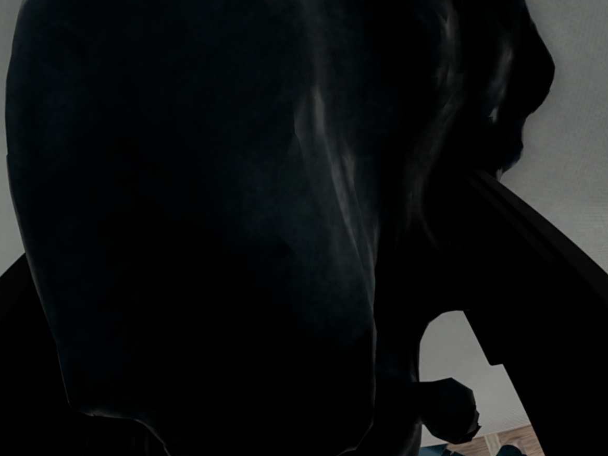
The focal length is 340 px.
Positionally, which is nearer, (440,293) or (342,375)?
(342,375)

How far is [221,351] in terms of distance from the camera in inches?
0.84

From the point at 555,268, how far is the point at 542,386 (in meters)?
0.018

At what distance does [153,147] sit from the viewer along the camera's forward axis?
18 millimetres

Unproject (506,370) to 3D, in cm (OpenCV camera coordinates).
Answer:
(3.5, 2.5, 4.7)

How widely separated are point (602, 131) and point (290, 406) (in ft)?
0.460

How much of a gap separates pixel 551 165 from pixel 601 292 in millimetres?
90

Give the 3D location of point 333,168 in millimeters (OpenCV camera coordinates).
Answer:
(3, -5, 30)

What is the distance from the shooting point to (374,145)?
3.9 cm

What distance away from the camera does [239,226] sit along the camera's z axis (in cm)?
2.0

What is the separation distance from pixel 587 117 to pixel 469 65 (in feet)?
0.286

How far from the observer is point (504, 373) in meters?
0.161

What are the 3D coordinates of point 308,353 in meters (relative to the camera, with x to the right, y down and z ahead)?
(0.000, 0.010, 0.027)

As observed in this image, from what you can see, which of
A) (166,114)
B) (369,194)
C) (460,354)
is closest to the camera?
(166,114)

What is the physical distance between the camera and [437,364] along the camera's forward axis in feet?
0.491

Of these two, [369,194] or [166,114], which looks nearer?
[166,114]

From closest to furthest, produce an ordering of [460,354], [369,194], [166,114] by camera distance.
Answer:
[166,114]
[369,194]
[460,354]

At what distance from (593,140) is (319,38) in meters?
0.128

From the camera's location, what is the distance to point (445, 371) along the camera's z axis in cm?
15.4

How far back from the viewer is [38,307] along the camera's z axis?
30 mm

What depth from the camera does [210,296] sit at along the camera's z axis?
0.020 m

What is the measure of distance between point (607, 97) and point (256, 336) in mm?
141
